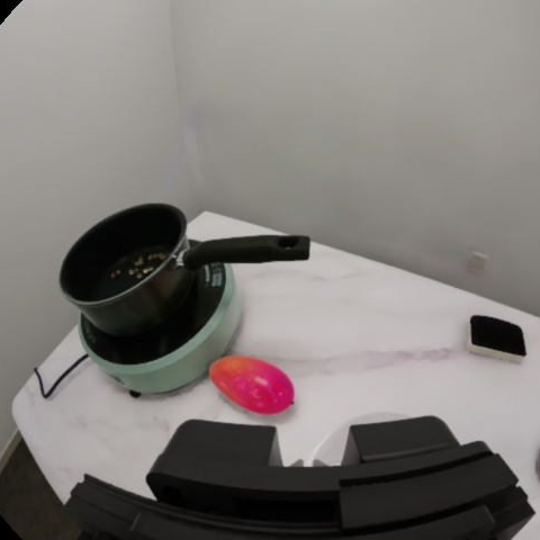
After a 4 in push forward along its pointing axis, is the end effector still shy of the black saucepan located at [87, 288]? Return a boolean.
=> true
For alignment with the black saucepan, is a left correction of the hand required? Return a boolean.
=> true
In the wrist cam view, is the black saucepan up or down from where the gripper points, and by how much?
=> The black saucepan is 2.1 in up.
